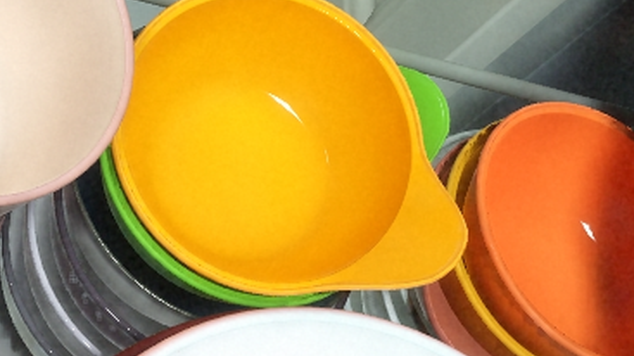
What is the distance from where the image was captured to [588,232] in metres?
0.68

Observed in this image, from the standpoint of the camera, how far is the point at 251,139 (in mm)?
603

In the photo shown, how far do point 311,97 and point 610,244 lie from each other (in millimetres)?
143

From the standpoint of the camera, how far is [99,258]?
56.8 cm

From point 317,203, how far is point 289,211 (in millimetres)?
11

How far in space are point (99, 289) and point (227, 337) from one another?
9.4 centimetres

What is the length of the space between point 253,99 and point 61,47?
0.247 feet

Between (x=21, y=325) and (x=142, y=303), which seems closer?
(x=142, y=303)

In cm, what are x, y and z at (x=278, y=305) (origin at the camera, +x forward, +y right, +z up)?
(55.7, -1.2, -4.1)

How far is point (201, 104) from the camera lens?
60.0 cm

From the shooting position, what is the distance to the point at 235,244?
58.8 cm

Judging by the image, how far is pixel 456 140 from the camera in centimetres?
66.8

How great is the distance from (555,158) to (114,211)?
0.19 metres

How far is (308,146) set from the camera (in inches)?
23.97

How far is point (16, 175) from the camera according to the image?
1.852 feet

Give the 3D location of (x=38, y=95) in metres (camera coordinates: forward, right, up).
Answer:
(0.576, -0.093, 0.027)

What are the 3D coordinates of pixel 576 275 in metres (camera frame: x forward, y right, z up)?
(0.664, 0.098, -0.037)

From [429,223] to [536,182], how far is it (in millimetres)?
112

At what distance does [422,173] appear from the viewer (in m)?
0.58
